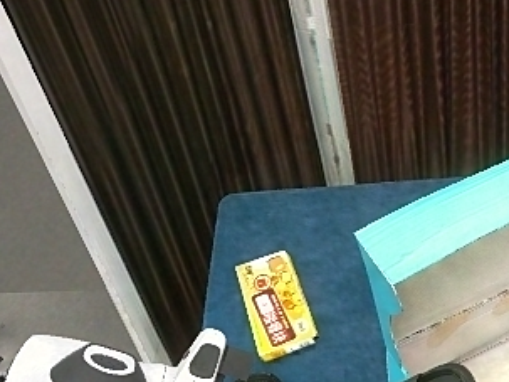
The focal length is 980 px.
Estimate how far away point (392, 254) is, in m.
1.021
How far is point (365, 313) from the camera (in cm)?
133.0
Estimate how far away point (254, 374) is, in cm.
125.8
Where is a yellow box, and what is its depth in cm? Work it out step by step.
Position in the image: (281, 325)
Edge pixels: (248, 314), (303, 296)
Size in pixels = √((303 − 248)² + (314 − 296)²) = 58 px
Actual size ≈ 7.9 cm
Distance from the camera = focal length × actual size ÷ size in pixels = 980 × 7.9 ÷ 58 = 133.5 cm
